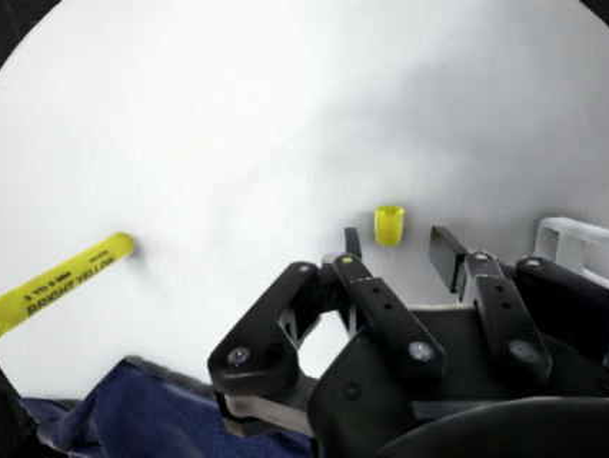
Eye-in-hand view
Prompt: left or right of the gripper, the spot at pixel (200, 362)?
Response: left

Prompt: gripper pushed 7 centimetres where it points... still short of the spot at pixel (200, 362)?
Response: no

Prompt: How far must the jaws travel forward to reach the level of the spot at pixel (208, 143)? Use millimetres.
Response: roughly 39 millimetres

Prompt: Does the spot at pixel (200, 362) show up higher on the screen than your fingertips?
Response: no

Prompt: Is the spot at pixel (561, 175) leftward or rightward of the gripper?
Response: right

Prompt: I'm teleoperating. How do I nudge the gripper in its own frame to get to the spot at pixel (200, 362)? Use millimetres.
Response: 155 millimetres left / 141 millimetres down / 35 millimetres forward

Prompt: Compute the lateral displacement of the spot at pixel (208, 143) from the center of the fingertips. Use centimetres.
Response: 11.9 centimetres left

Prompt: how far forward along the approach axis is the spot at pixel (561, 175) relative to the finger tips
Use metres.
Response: roughly 0.036 metres

